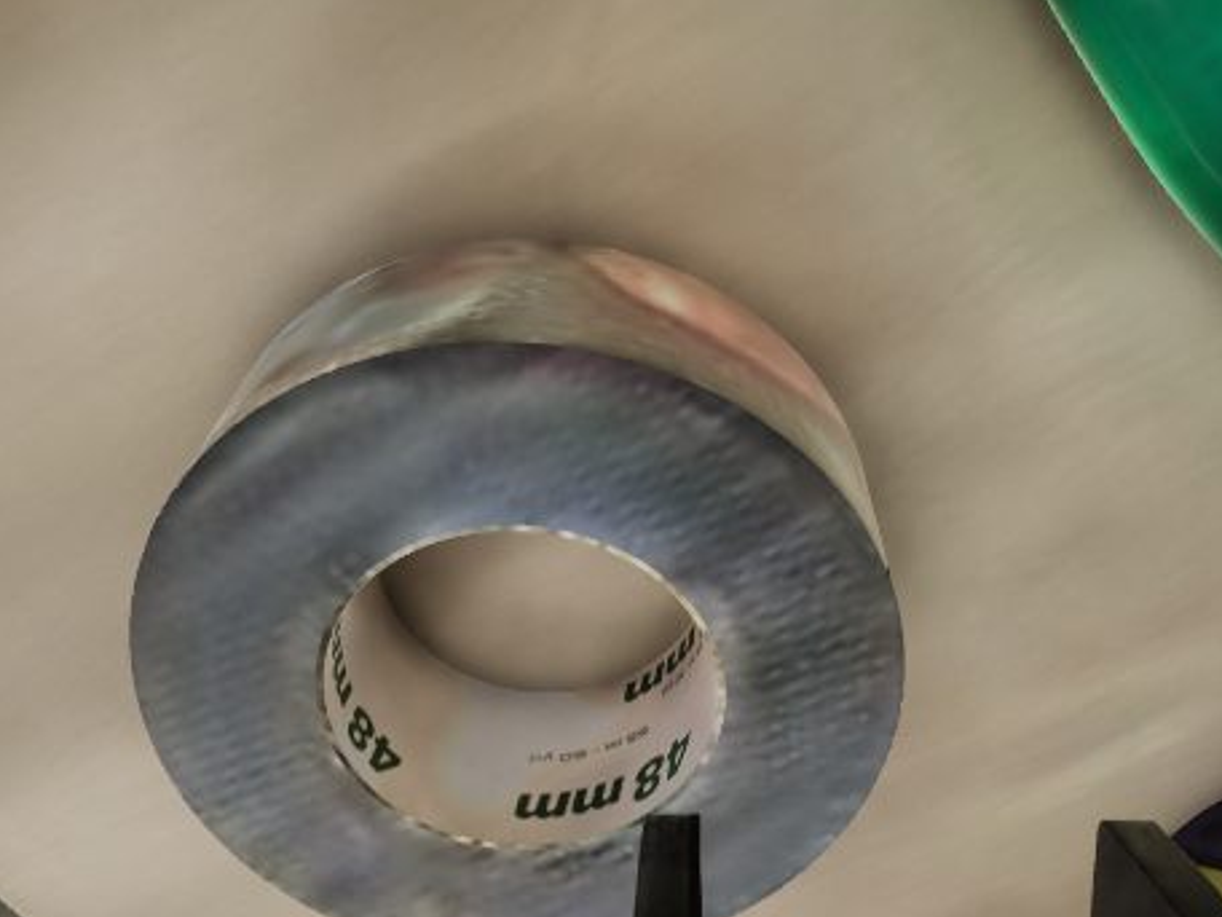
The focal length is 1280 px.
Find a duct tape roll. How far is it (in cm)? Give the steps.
Pixel: (245, 585)
Endpoints: (131, 663), (878, 535)
Apparent size = √((878 − 131)² + (663 − 535)²) = 758 px
Physical size ≈ 13.2 cm
Distance from the camera = focal length × physical size / apparent size = 1280 × 13.2 / 758 = 22.3 cm
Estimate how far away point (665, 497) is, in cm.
21.0
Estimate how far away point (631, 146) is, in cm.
22.9
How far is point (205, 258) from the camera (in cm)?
23.8
